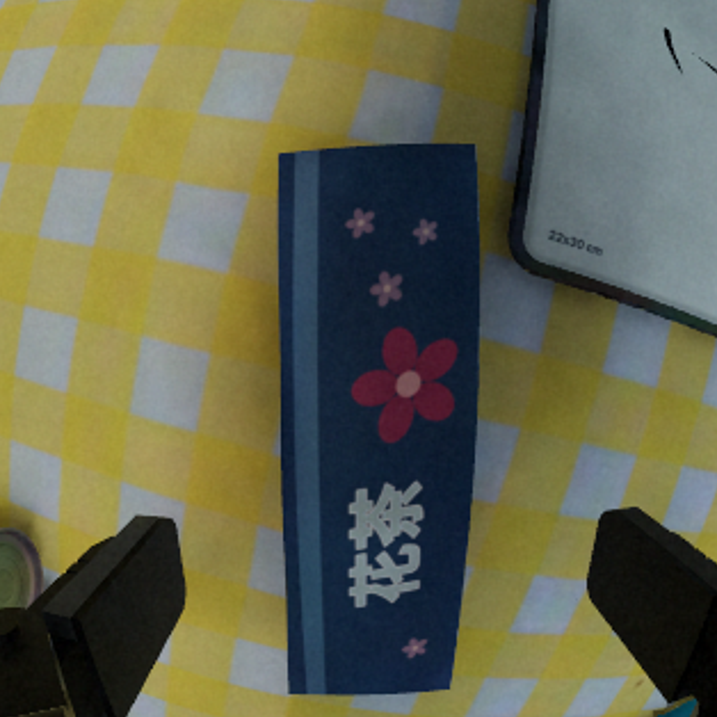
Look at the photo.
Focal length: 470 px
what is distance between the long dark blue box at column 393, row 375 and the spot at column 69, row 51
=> Around 18.8 cm
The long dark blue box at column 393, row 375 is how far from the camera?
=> Around 11.5 cm
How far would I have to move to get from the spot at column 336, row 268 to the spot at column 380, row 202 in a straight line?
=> Around 2.0 cm
